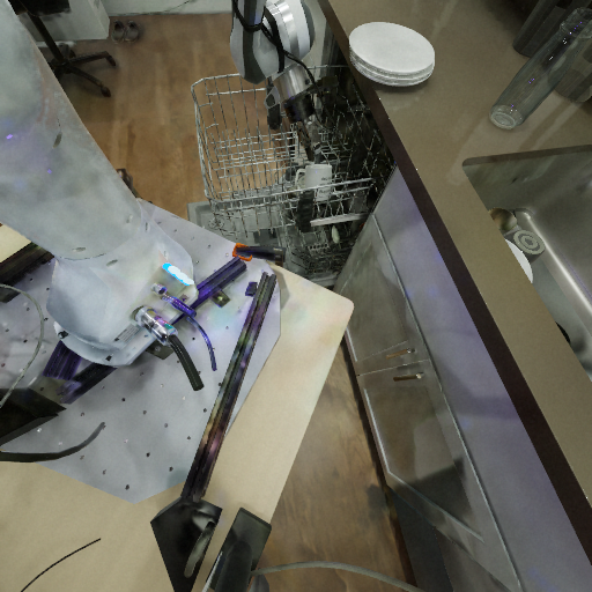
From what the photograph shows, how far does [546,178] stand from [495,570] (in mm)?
881

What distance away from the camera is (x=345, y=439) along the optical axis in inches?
43.54

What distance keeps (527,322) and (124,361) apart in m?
0.604

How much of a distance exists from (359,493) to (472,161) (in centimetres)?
123.7

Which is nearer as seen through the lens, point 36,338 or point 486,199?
point 36,338

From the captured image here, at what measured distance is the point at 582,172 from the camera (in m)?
0.606

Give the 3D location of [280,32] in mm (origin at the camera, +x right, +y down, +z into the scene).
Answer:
(-31, -524, 488)

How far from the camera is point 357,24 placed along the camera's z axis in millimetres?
668

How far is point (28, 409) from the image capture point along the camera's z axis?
32.7 cm

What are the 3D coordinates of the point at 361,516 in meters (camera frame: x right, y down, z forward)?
(0.269, 0.907, 1.008)

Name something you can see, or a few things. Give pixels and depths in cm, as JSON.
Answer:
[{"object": "clear glass container", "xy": [533, 93], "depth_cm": 46.8}, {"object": "cabinet door", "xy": [378, 297], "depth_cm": 76.2}, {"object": "white plate", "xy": [398, 54], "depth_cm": 57.1}]

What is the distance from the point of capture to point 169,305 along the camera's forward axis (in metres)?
0.390

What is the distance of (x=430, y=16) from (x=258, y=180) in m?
1.129

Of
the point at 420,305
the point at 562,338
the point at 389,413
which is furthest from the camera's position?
the point at 389,413

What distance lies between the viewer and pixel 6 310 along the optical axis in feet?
1.347

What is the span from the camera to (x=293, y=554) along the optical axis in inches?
37.44

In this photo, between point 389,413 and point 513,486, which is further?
point 389,413

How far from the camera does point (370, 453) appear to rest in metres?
1.092
